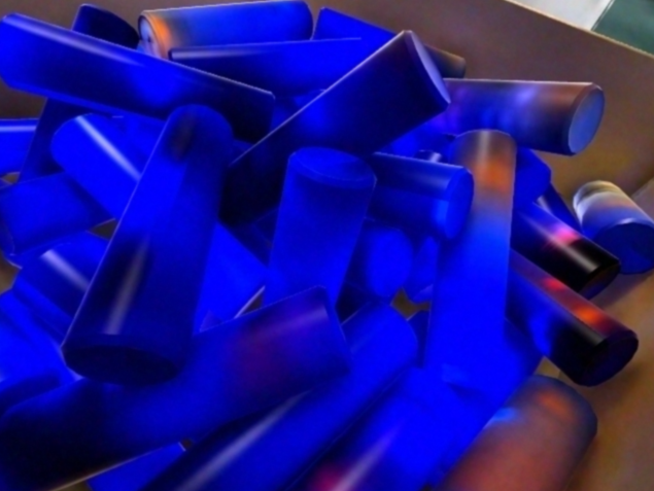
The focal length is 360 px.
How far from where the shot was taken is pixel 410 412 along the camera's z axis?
7.8 centimetres

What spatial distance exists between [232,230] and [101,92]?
50 mm

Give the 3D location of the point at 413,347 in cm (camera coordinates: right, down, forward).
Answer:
(2.1, 2.5, 8.9)

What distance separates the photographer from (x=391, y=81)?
6.9 cm

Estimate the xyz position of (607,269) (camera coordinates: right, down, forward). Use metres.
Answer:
(0.080, 0.006, 0.103)

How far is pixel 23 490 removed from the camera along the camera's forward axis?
0.07 meters

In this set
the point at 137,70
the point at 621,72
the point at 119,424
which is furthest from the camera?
the point at 621,72

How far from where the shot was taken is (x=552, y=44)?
14.3 cm

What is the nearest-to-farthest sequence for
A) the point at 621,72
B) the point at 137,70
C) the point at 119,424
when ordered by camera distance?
the point at 119,424, the point at 137,70, the point at 621,72

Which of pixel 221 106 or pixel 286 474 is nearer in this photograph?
pixel 286 474

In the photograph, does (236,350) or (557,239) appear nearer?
(236,350)

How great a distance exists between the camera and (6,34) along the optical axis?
82mm

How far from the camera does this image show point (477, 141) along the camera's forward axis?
9.8cm

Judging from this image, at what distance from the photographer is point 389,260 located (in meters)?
0.09

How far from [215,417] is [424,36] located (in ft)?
0.60

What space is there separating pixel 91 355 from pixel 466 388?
90 mm

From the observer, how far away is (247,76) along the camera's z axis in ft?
0.38

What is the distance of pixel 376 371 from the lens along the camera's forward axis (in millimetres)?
83

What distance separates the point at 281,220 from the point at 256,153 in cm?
2.6

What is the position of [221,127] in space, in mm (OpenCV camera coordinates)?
(-28, -32, 94)

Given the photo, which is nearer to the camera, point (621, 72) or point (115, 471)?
point (115, 471)

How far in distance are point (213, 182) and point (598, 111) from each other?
0.335 ft

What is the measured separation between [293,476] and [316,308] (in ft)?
0.11
